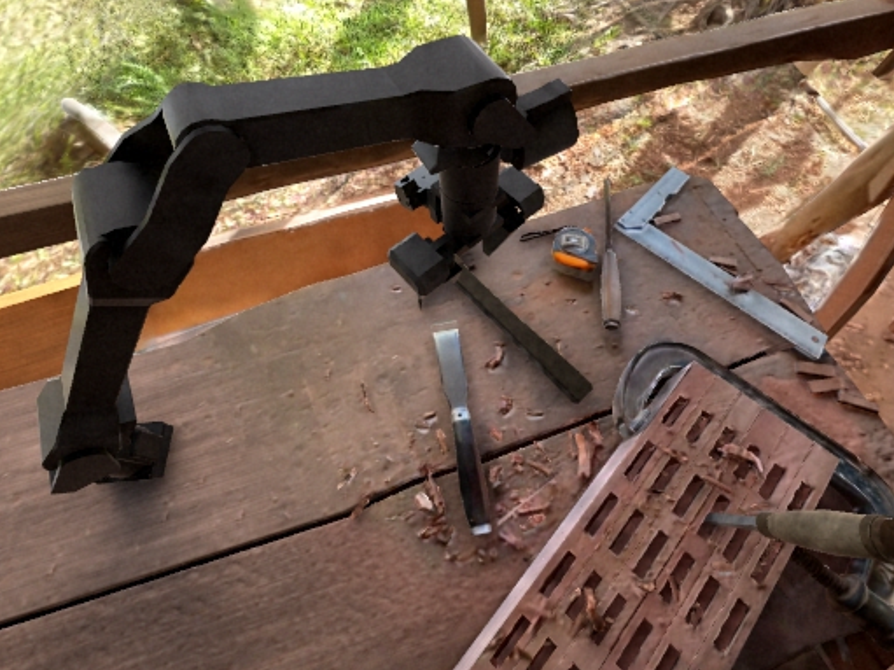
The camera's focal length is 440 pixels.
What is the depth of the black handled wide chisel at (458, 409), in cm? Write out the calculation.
True size ≈ 24.0 cm
Edge pixels: (444, 331), (481, 533)
Apparent size = √((481 − 444)² + (533 − 331)²) = 205 px
Distance = focal length × true size / apparent size = 440 × 24.0 / 205 = 51.5 cm
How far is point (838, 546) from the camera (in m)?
0.274
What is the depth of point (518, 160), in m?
0.402
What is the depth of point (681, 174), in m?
0.686
